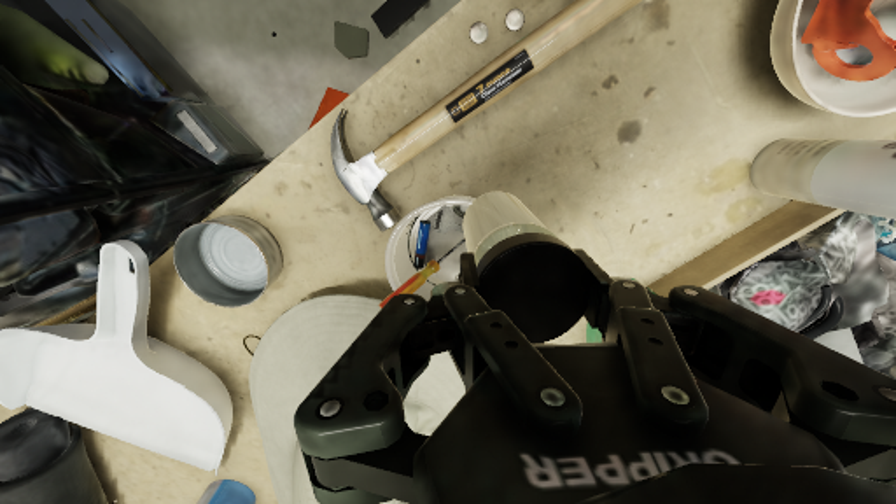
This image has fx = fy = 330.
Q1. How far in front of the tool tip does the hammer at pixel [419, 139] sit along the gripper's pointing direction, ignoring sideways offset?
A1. 137 mm.

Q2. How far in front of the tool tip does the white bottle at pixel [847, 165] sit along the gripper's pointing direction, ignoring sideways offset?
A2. 80 mm.

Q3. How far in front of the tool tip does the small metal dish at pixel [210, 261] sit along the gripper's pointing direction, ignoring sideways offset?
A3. 153 mm.

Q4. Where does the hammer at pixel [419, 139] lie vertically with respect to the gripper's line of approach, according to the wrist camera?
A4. Up: 53 mm.

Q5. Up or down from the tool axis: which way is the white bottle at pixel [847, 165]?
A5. Up.

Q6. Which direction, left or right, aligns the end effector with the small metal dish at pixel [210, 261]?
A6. Left.

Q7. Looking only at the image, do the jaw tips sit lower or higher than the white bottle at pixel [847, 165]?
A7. Lower.

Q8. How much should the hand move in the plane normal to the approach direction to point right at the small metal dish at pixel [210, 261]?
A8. Left: 279 mm and down: 67 mm.

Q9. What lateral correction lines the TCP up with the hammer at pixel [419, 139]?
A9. Left: 61 mm.

